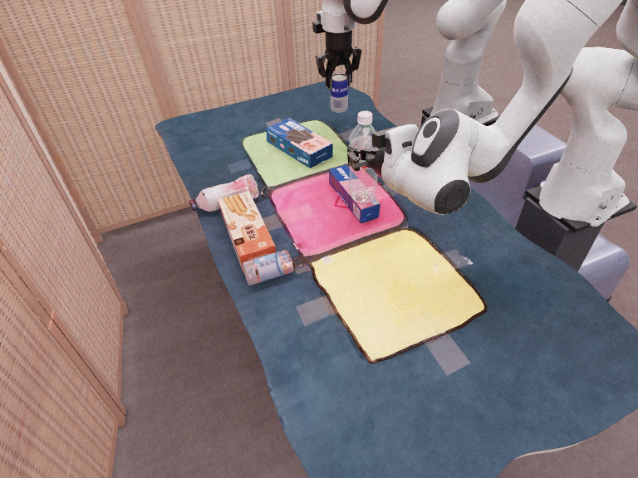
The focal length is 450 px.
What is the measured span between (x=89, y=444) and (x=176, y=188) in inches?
48.94

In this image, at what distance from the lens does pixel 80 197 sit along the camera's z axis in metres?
2.009

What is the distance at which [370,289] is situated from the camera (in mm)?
994

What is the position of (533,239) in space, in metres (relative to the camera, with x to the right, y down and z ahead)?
(0.581, 0.001, 1.228)

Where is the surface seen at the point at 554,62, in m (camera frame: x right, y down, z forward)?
(0.358, -0.268, 0.690)

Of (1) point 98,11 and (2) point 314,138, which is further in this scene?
(1) point 98,11

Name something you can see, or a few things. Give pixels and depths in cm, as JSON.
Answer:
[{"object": "drink can", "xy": [335, 94], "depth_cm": 135.4}, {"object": "pink cloth", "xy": [302, 206], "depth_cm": 120.8}, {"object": "yellow cloth", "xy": [389, 290], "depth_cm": 99.1}]

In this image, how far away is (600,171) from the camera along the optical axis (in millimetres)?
1037

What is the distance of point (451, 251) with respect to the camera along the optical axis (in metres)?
1.072

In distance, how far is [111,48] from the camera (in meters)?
1.687

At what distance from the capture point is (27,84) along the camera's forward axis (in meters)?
1.658

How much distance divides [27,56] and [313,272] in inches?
54.18

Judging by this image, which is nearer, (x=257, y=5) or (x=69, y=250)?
(x=69, y=250)

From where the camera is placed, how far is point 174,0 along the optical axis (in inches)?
64.92

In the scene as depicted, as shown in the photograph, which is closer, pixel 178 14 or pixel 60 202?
pixel 60 202

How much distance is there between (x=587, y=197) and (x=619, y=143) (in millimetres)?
144

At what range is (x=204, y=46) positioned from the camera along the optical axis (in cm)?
178.9

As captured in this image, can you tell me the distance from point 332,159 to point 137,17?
0.949 m
